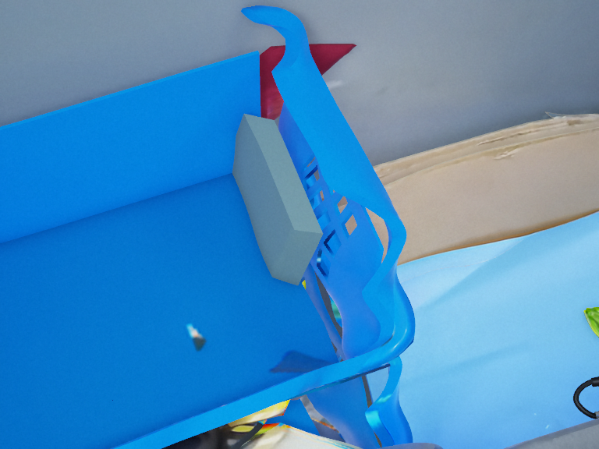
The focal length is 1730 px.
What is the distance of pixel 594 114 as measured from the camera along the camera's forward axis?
2.10m

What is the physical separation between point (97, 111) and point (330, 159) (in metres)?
0.24

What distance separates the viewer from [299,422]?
1936 millimetres

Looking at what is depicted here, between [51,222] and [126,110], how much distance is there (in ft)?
0.56

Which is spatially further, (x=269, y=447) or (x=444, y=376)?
(x=444, y=376)

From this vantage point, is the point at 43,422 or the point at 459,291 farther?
the point at 459,291

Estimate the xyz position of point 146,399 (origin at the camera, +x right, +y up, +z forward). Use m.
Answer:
(-0.149, -0.171, 1.689)

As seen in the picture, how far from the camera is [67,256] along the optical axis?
1785 millimetres

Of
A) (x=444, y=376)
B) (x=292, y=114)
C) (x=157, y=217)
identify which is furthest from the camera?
(x=444, y=376)

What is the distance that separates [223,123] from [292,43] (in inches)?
4.75

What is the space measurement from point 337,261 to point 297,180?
8.9 cm

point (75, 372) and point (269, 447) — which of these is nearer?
point (75, 372)

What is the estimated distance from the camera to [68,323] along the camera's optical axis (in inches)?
68.49

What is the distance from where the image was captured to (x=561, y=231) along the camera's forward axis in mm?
2123

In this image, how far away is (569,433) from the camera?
1474mm

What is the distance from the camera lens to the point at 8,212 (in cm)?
176.0

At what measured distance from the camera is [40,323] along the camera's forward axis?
1.74 meters

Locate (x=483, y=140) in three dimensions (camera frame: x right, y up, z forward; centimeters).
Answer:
(21.6, 9.9, 204.2)

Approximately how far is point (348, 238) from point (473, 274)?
44.3 centimetres

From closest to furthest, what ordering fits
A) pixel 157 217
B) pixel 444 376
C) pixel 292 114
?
pixel 292 114 < pixel 157 217 < pixel 444 376

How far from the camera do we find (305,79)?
1690 mm

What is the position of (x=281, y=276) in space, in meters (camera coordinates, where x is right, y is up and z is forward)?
(-0.018, -0.053, 1.764)

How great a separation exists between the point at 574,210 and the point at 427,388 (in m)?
0.31
